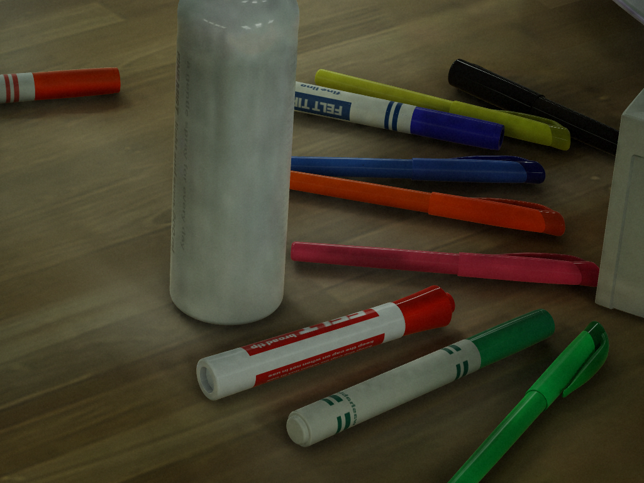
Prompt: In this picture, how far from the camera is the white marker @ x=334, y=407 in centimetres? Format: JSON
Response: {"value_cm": 88.9}

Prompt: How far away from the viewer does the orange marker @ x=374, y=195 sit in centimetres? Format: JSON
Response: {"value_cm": 104.8}

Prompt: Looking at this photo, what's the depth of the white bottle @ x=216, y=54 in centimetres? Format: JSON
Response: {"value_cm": 89.5}

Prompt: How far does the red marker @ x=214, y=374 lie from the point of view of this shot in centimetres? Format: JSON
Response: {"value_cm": 90.3}

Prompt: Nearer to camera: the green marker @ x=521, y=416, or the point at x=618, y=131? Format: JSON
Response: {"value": "green marker @ x=521, y=416"}

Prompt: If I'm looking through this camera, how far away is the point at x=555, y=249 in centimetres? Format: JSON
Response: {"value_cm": 103.0}

